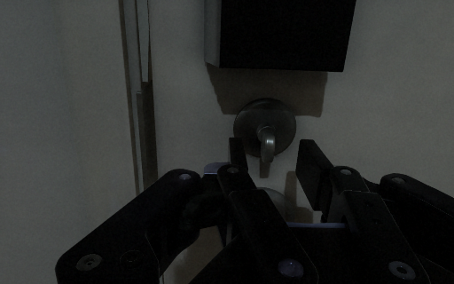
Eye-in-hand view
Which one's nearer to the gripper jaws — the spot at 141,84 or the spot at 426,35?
the spot at 141,84
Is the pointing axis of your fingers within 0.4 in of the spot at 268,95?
nope
